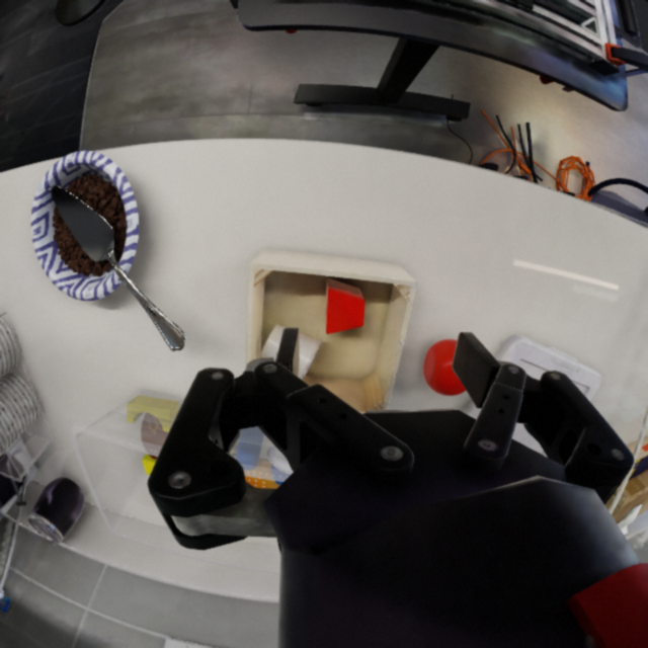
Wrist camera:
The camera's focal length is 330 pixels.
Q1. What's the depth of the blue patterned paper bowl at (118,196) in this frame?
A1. 10.6 inches

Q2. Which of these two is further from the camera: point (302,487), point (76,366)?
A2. point (76,366)

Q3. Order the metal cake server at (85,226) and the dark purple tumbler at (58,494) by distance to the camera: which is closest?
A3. the metal cake server

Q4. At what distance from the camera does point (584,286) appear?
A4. 12.6 inches

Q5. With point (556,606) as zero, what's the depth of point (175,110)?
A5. 36.5 inches

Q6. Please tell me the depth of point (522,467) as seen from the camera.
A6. 2.9 inches

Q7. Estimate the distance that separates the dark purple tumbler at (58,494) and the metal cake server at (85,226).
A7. 18.6 inches

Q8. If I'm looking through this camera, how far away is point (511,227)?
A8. 11.7 inches

